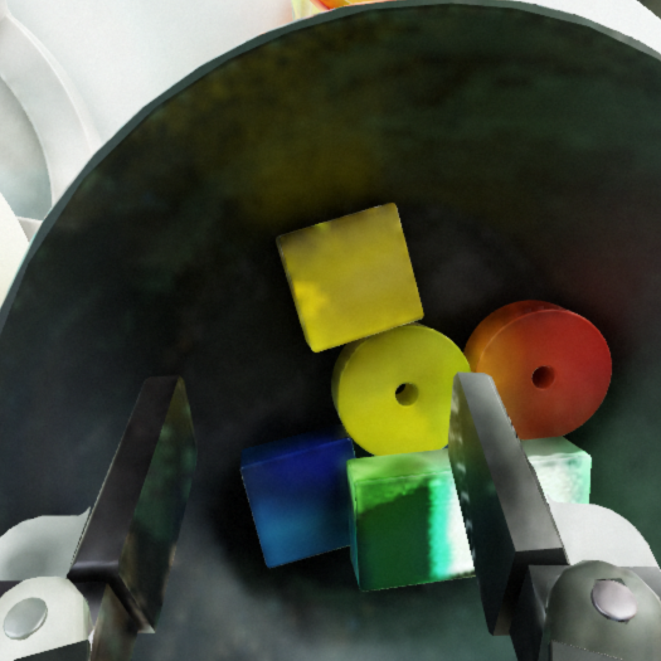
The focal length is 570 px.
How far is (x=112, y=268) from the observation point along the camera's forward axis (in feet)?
0.399

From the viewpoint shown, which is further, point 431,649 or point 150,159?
point 431,649

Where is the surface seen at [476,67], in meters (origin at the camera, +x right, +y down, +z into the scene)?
(0.029, -0.053, 0.117)

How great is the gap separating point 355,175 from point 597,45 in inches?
2.41

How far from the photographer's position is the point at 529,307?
5.89 inches

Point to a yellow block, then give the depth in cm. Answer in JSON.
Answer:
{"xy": [360, 297], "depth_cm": 14.1}

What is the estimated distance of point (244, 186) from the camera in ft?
0.447

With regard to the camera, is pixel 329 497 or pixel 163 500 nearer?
pixel 163 500

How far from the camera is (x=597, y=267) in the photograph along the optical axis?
0.506 feet

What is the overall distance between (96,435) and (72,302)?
3.6cm

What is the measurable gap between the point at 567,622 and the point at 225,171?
0.352 feet

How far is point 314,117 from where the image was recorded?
126 millimetres

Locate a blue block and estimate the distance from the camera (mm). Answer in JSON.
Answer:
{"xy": [314, 465], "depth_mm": 147}

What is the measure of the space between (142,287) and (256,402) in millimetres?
45

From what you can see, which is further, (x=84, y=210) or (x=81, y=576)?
(x=84, y=210)

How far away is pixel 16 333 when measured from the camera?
9.9 cm

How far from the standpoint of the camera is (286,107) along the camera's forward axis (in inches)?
4.70

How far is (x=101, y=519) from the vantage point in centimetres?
7.5

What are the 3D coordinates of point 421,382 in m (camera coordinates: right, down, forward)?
(0.024, 0.014, 0.149)
